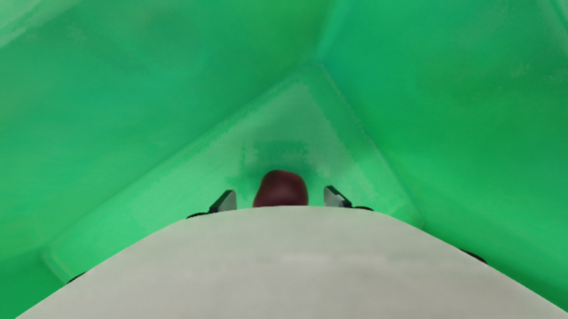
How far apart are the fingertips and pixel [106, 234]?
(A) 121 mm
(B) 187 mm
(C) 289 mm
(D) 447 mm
(B) 187 mm

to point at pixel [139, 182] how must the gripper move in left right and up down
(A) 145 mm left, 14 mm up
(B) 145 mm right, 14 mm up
(A) 145 mm left, 14 mm up

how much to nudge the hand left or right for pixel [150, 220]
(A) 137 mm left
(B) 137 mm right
(A) 137 mm left

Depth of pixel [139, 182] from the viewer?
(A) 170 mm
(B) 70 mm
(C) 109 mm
(A) 170 mm

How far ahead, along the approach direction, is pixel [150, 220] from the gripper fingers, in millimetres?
19 mm

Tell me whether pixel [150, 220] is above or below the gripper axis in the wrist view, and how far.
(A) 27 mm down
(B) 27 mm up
(A) 27 mm down

